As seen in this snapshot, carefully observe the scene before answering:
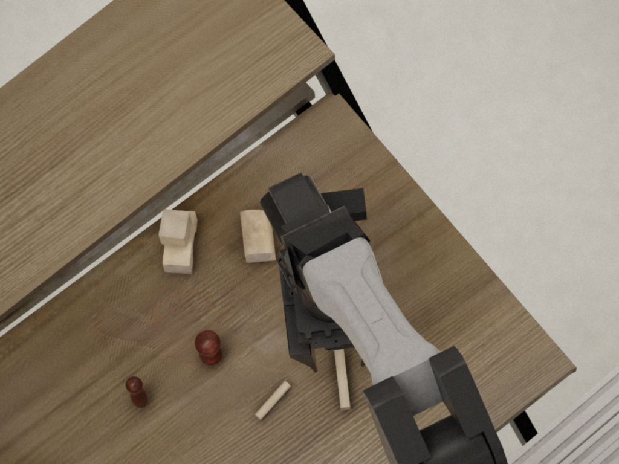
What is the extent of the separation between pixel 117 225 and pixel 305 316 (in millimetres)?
224

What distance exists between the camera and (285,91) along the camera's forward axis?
2490 millimetres

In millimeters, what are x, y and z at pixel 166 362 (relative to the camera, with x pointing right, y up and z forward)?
(-152, -139, 2541)

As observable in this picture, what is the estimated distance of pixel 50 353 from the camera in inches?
100.39

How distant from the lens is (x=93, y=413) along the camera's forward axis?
252.6 cm

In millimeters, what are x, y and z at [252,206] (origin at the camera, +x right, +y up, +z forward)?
(-61, 28, 2593)

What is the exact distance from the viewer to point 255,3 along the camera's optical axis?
8.279 ft

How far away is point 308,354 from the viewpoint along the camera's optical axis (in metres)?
2.399

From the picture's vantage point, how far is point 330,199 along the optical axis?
2.388m

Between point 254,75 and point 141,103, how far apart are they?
121mm

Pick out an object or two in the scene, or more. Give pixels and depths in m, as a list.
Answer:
- light wooden block (258,239): 2.548 m
- dark red knobbed cylinder (204,342): 2.485 m

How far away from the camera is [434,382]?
2090mm

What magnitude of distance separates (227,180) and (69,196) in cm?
21.3

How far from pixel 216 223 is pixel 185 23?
0.224 meters

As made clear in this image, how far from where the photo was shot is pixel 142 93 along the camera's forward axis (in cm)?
249.6
